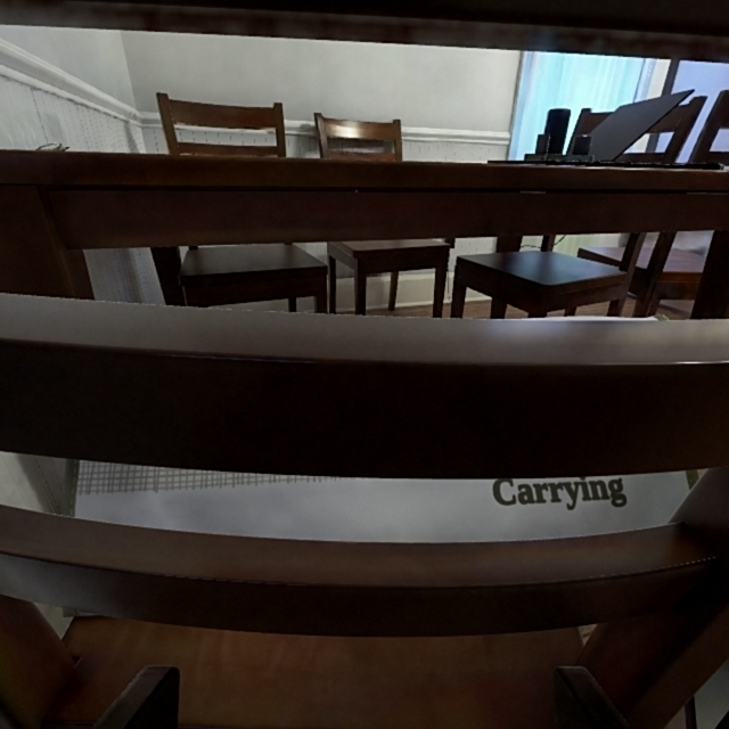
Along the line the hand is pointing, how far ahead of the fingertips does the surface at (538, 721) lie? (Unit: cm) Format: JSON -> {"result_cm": 16.0}
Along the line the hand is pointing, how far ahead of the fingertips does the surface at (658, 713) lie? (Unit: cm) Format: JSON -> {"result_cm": 11.7}
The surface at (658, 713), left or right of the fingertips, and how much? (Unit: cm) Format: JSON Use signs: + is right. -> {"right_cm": 15.2}
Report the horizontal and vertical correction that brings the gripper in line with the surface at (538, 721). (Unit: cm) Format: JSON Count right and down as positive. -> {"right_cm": 10.4, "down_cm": 13.9}
